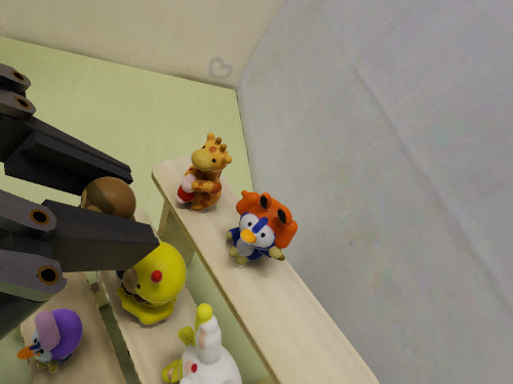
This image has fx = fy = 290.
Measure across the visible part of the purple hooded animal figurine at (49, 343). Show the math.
Actual size: about 4.4 cm
Opposite edges: (38, 368), (67, 309)
Size in pixels = sqrt((67 - 38)^2 + (368 - 309)^2) = 66 px
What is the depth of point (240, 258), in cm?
18.3
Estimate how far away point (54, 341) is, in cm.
16.5
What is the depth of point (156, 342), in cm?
18.7
